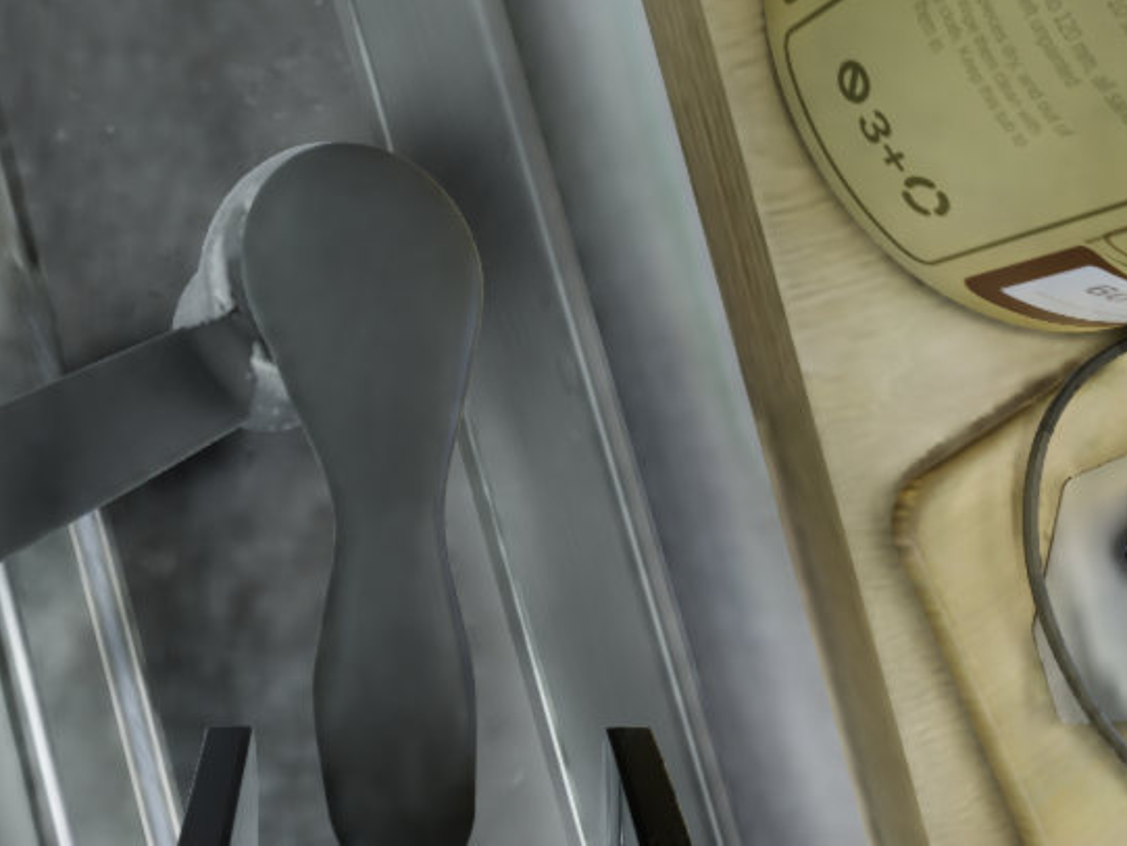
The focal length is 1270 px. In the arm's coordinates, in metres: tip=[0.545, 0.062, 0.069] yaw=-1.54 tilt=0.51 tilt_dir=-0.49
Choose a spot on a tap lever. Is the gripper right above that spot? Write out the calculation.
Tap lever: at (369, 411)
Going straight down, the gripper lands at: (285, 695)
Error right in the picture ~ -0.009 m (as if seen from straight overhead; perspective puts the point's pixel right of the landing spot)
Error up in the picture ~ 0.052 m
Picture right, in the arm's axes = (cos(yaw), sin(yaw)) = (cos(-1.54), sin(-1.54)) = (0.031, -1.000)
Picture up, in the arm's axes = (-sin(yaw), cos(yaw)) = (1.000, 0.031)
Move = error right * picture right + error up * picture up = -0.009 * (0.031, -1.000) + 0.052 * (1.000, 0.031) = (0.052, 0.011) m
Target = tip + move = (0.545, 0.062) + (0.052, 0.011) = (0.597, 0.073) m
Distance to move = sqrt(0.052**2 + 0.011**2) = 0.053 m
Lined up (within 0.02 m)? 0.053 >= 0.02, so no
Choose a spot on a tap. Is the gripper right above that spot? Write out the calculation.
Tap: at (213, 319)
Going straight down, the gripper lands at: (285, 695)
Error right in the picture ~ -0.029 m
Error up in the picture ~ 0.071 m
Picture right, in the arm's axes = (cos(yaw), sin(yaw)) = (cos(-1.54), sin(-1.54)) = (0.031, -1.000)
Picture up, in the arm's axes = (-sin(yaw), cos(yaw)) = (1.000, 0.031)
Move = error right * picture right + error up * picture up = -0.029 * (0.031, -1.000) + 0.071 * (1.000, 0.031) = (0.070, 0.031) m
Target = tip + move = (0.545, 0.062) + (0.070, 0.031) = (0.615, 0.093) m
Distance to move = sqrt(0.070**2 + 0.031**2) = 0.077 m
Lined up (within 0.02 m)? 0.077 >= 0.02, so no
